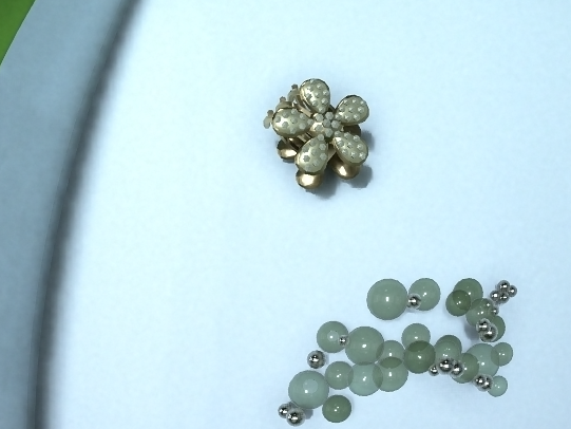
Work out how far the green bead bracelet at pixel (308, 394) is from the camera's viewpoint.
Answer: It's about 6.0 centimeters away.
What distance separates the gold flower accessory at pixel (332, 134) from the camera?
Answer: 6.6 centimeters from the camera.
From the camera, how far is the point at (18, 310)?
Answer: 7.1 centimeters.
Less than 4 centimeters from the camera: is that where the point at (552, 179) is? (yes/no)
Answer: no
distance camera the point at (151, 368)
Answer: About 7.2 centimeters.
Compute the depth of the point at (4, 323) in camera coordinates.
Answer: Roughly 6.7 centimeters.
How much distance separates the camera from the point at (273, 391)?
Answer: It's 6.8 centimeters away.
